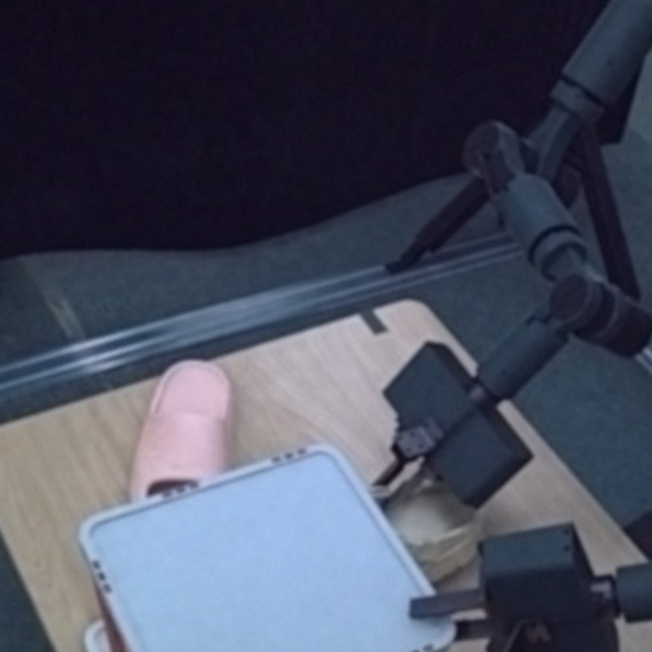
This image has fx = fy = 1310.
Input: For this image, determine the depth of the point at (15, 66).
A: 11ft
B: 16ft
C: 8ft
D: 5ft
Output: C: 8ft
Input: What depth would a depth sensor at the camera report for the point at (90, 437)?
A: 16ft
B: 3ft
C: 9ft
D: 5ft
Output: D: 5ft
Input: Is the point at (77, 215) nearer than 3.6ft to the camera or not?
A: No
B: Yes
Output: A: No
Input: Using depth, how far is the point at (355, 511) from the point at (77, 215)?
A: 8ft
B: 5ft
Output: B: 5ft
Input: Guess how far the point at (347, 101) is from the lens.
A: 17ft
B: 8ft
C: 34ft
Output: B: 8ft
